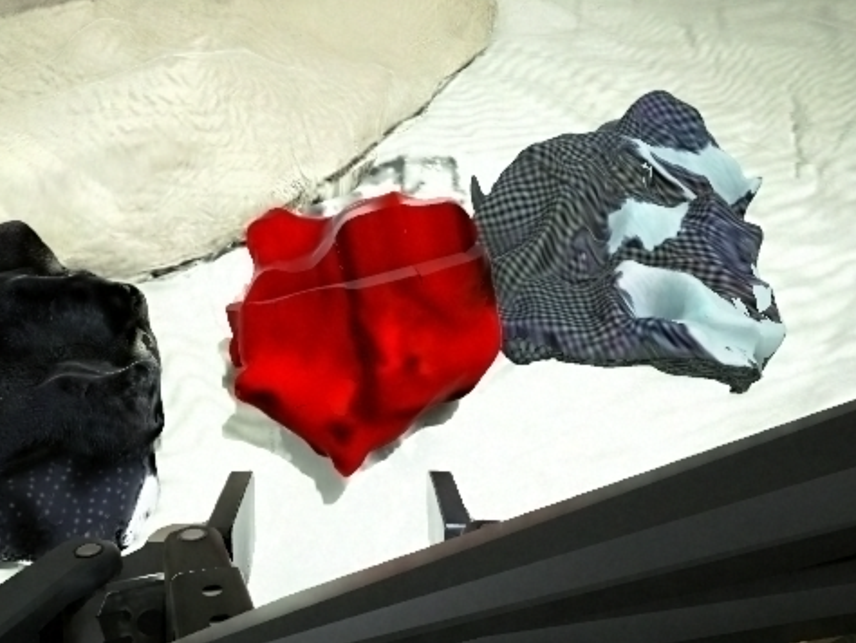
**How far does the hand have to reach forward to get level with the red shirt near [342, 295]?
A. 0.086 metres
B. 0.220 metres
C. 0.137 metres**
B

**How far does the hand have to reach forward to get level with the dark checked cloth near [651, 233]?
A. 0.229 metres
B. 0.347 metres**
B

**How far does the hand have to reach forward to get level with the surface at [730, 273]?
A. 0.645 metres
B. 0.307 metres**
B

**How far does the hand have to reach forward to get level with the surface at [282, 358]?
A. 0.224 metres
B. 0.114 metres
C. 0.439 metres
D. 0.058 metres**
A

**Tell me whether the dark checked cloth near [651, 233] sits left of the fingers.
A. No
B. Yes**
A

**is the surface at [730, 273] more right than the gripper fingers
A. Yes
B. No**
A

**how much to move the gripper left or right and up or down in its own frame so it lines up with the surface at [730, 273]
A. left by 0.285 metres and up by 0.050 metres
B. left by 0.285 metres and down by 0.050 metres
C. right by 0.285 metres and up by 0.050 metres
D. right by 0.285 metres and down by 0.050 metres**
C

